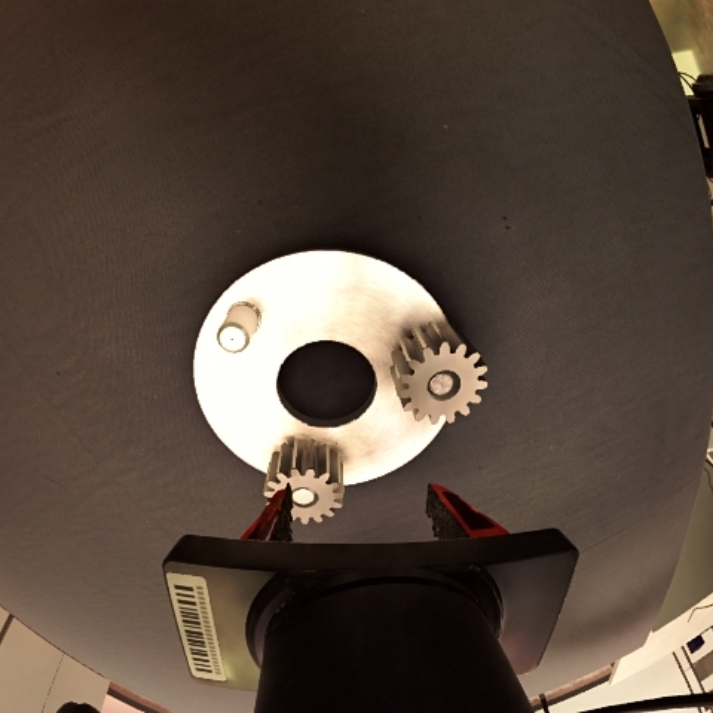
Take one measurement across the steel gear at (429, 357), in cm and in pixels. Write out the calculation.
Actual size: about 4.4 cm
Endpoints: (414, 326), (456, 411)
Size in pixels = sqrt((456 - 414)^2 + (411 - 326)^2) = 95 px
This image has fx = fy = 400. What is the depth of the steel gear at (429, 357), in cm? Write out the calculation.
Distance from the camera = focal length * actual size / size in pixels = 400 * 4.4 / 95 = 18.5 cm
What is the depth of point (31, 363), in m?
0.207
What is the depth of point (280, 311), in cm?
18.6
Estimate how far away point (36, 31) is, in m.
0.123
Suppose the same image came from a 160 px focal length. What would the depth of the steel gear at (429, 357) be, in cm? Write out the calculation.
Distance from the camera = focal length * actual size / size in pixels = 160 * 4.4 / 95 = 7.4 cm
